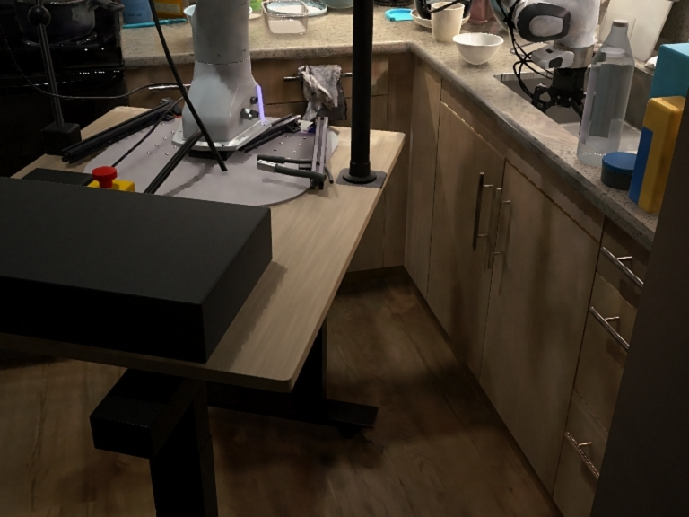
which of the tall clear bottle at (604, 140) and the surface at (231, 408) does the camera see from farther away surface at (231, 408)
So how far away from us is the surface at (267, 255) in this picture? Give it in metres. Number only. 1.2
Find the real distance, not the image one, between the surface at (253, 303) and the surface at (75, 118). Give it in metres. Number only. 1.1
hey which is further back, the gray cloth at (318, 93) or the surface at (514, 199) gray cloth at (318, 93)
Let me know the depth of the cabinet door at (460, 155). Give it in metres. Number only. 2.1
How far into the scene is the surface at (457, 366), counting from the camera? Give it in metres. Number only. 2.4
